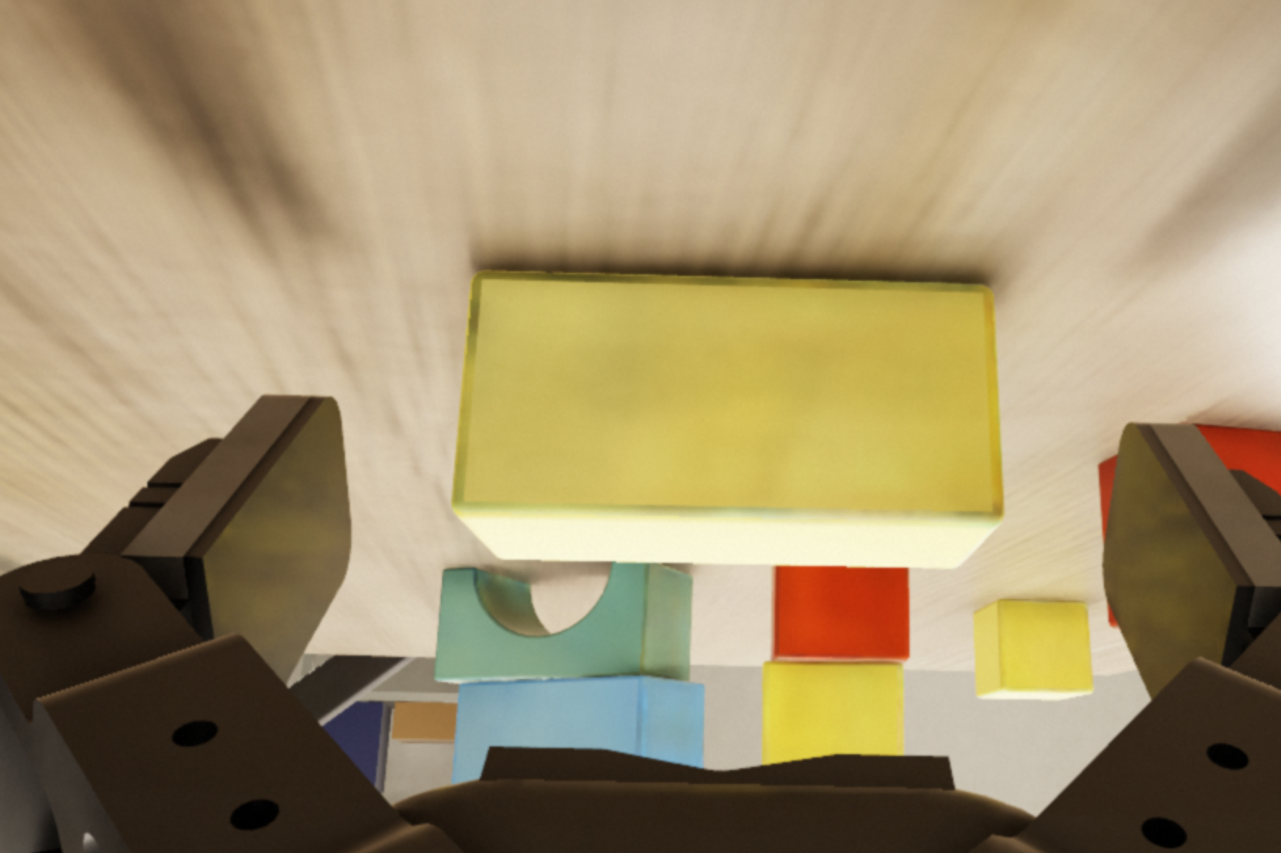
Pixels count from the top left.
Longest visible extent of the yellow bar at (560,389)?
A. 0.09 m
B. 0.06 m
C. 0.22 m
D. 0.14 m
B
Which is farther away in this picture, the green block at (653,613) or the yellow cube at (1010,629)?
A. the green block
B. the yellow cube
B
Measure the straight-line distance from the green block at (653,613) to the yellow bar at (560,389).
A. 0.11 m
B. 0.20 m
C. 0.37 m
B
